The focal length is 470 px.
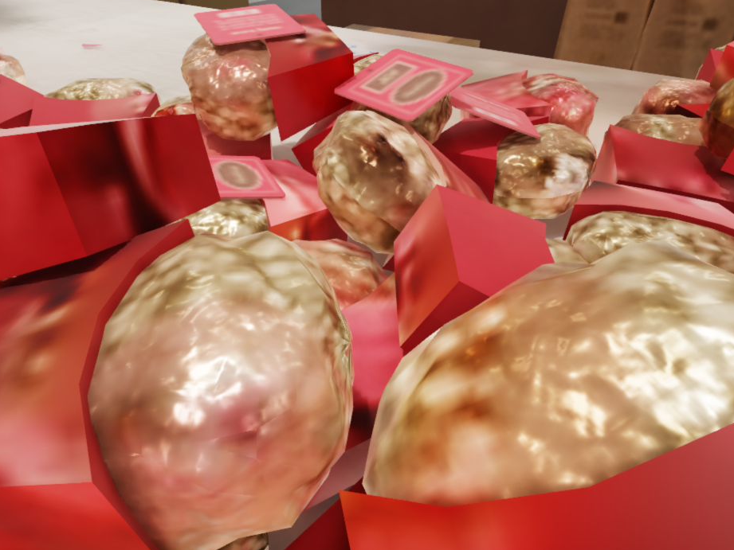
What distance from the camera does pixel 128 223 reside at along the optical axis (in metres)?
0.120

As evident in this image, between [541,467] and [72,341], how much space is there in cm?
8.3

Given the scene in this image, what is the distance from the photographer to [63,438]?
70 mm

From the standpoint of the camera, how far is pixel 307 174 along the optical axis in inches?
9.57

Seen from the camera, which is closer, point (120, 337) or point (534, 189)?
point (120, 337)

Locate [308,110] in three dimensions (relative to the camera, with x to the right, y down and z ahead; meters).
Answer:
(-0.032, -0.090, 0.257)

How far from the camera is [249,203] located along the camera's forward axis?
0.204 metres

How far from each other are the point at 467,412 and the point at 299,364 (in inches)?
1.14

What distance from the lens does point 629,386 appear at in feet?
0.207

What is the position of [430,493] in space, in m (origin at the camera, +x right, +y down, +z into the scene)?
(0.010, 0.033, 0.071)

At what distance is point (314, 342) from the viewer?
0.087m

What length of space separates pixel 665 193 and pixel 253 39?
0.222 m

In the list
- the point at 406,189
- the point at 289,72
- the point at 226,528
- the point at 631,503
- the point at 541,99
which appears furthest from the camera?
the point at 541,99

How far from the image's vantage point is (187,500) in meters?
0.071

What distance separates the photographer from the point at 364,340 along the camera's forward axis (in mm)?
147

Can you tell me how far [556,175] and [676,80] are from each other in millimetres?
179

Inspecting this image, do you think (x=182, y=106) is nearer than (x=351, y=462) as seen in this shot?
No
